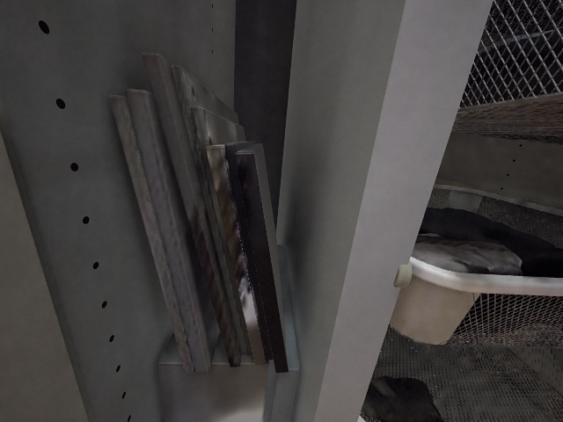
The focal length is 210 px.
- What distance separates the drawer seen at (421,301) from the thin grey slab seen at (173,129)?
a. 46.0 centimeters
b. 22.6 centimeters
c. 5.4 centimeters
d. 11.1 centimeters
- b
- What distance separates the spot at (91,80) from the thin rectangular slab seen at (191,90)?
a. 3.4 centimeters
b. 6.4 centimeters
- b
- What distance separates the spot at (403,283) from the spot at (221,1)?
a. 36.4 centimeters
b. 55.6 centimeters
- b
